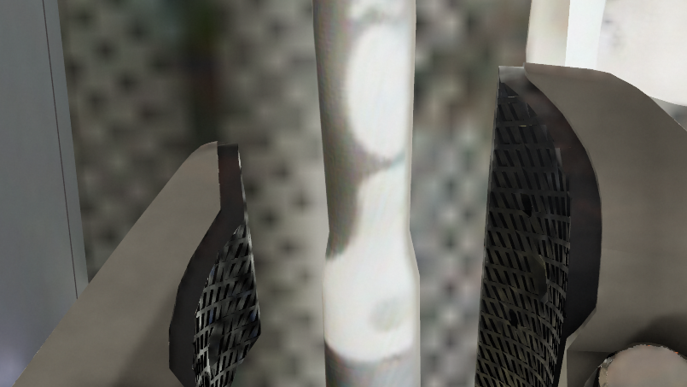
(1) What's the z-distance of the slender rod seen at column 381, row 354 from the camera in centimetres? Roughly is fine. Digits only.
Solution: 15
(2) From the viewpoint of this shot, is point column 379, row 340 under 20 cm away? Answer yes or no.
Solution: yes
(3) If I'm looking through this camera, how far away is point column 61, row 295 in centimetres? Roughly is fine. Digits only.
Solution: 15
(4) what's the real distance point column 61, row 295 to the slender rod seen at column 381, row 354
Give it in centimetres. Roughly is fine. Digits only.
Solution: 5
(5) Point column 658, row 20 and point column 530, row 107: which of them is farther from the lens?
Solution: point column 658, row 20
(6) Which is farther out, point column 125, row 113 or point column 74, row 331?
Solution: point column 125, row 113
(7) How far off is point column 93, row 80 from whoever took this picture in centimetres? Roughly is fine. Digits only.
Solution: 15
